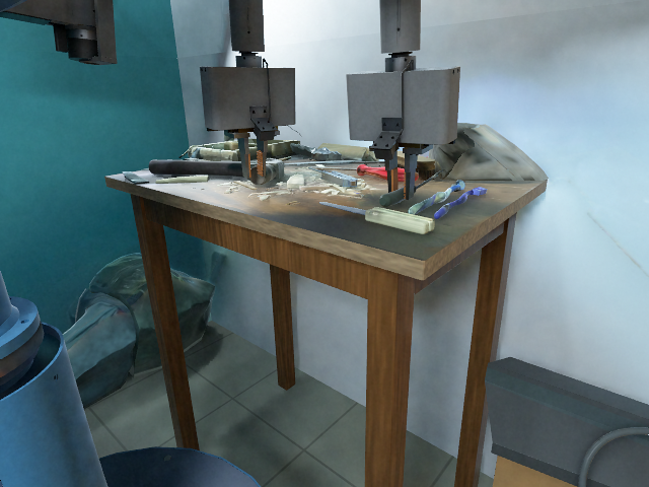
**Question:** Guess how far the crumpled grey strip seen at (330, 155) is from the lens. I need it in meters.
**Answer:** 0.919 m

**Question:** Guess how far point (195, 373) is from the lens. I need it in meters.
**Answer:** 1.379 m

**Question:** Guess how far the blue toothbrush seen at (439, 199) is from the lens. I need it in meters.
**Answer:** 0.569 m

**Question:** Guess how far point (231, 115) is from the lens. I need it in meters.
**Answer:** 0.594 m

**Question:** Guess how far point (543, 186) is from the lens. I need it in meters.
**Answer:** 0.694 m

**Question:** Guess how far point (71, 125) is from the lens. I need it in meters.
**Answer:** 1.176 m

